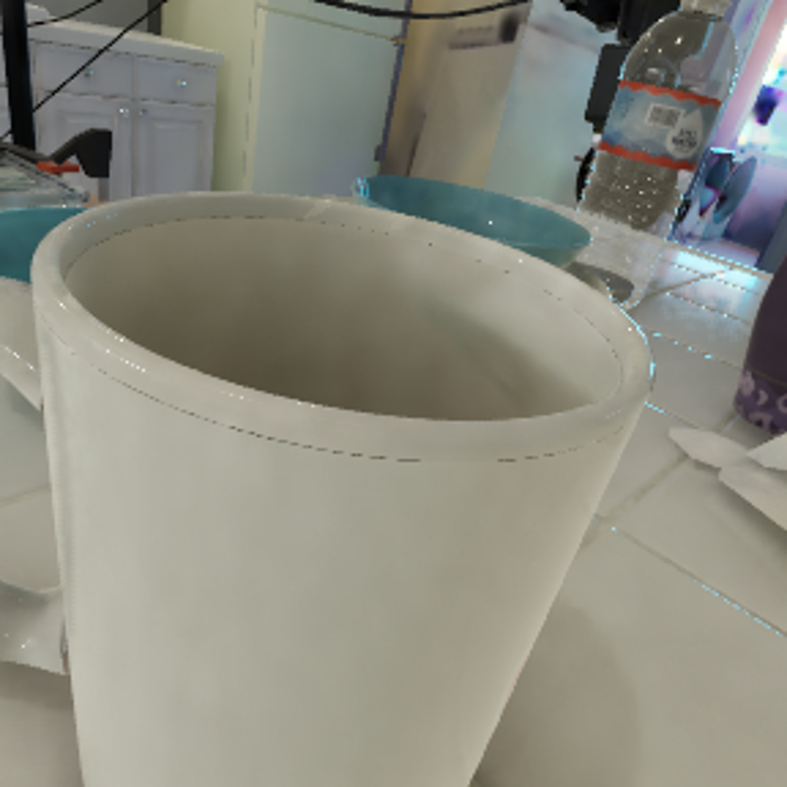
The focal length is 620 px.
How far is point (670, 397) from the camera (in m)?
0.323
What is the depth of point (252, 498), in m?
0.057
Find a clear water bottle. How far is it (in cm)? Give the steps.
Pixel: (673, 102)
Edge pixels: (607, 125), (696, 164)
Span in the image = √((696 − 607)² + (164 − 125)²) = 97 px
Real span ≈ 5.9 cm
Depth = focal length × real span / span in the image = 620 × 5.9 / 97 = 37.7 cm
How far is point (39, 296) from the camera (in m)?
0.065
